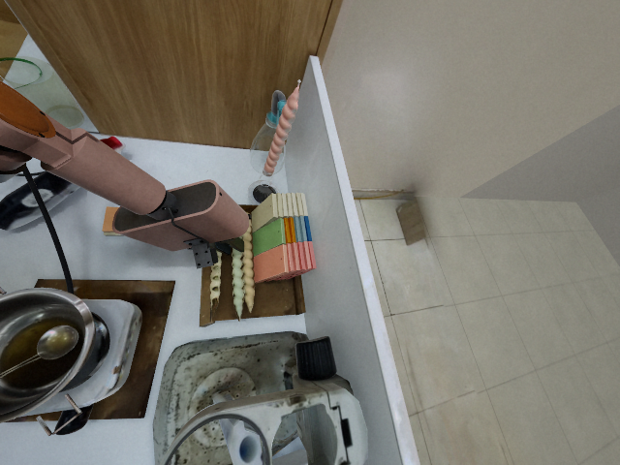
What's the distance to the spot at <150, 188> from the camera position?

That's 224 mm.

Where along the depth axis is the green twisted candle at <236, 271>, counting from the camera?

Somewhere near 394 mm.

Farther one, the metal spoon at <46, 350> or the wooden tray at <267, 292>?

The wooden tray is the farther one.

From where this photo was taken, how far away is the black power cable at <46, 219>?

That's 322 mm.

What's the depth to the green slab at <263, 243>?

I'd say 410 mm.

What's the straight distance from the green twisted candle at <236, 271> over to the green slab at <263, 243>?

approx 70 mm

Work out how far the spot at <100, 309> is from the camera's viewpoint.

The camera is 305 mm from the spot at <100, 309>.

